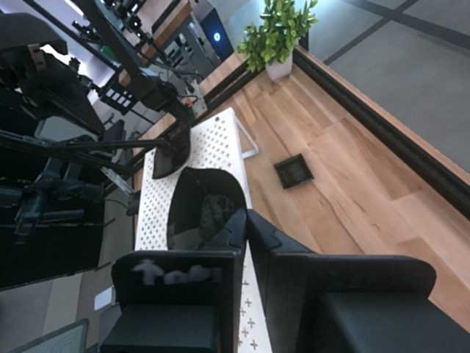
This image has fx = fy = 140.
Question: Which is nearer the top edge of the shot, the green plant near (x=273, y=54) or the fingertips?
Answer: the green plant near (x=273, y=54)

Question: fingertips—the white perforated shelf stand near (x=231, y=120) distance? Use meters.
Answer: approximately 0.168 m

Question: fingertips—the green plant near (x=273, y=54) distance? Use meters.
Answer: approximately 0.321 m

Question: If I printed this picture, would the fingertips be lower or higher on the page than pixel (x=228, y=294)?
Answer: higher

